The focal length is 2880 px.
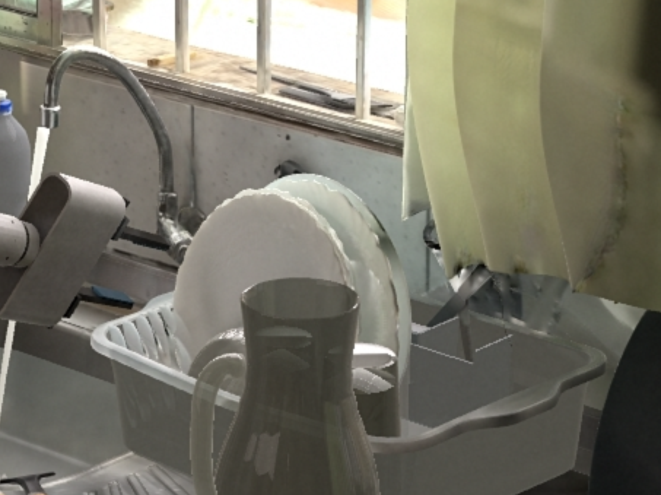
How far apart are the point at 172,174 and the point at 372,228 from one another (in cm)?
39.7

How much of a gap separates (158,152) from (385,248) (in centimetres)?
42.2

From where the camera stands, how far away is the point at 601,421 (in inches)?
104.91

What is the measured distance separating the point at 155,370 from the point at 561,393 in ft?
1.264

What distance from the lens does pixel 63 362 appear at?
3170 millimetres

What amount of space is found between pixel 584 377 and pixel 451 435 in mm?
192

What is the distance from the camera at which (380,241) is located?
2779 mm

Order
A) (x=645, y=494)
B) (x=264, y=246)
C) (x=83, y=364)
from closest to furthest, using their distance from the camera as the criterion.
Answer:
(x=645, y=494)
(x=264, y=246)
(x=83, y=364)

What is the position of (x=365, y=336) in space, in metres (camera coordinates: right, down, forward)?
(0.034, 0.086, 2.798)

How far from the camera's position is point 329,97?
3108mm

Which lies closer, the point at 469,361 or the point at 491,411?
the point at 491,411

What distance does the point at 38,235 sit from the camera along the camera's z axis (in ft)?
9.472

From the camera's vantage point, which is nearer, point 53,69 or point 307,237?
point 307,237

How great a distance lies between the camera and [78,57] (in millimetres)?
3004

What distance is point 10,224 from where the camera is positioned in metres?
2.854

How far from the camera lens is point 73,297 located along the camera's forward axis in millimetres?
2961

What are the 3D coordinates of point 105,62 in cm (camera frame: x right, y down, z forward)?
(-23.6, -19.5, 302.7)
